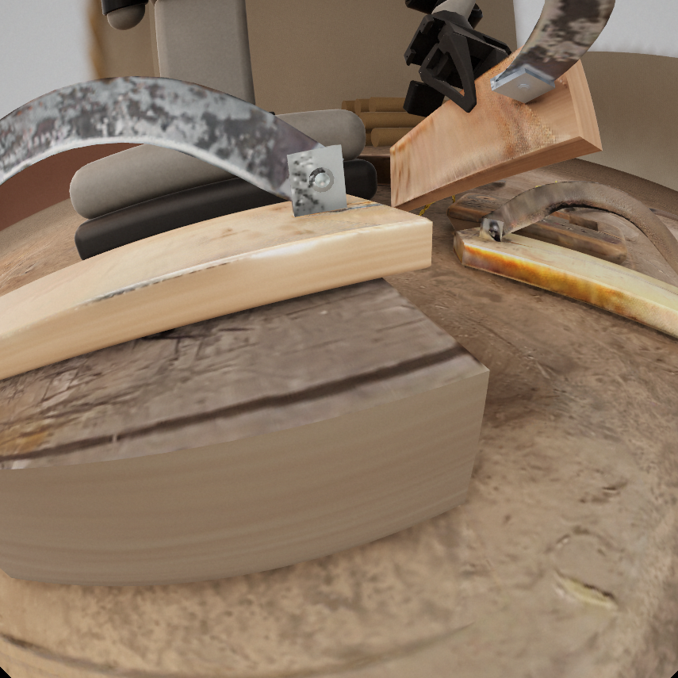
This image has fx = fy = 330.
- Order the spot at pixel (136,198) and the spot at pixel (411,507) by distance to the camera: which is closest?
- The spot at pixel (411,507).
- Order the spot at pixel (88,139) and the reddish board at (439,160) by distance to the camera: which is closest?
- The spot at pixel (88,139).
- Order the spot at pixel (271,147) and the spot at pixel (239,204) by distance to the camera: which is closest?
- The spot at pixel (271,147).
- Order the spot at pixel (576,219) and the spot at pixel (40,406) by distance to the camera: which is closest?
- The spot at pixel (40,406).
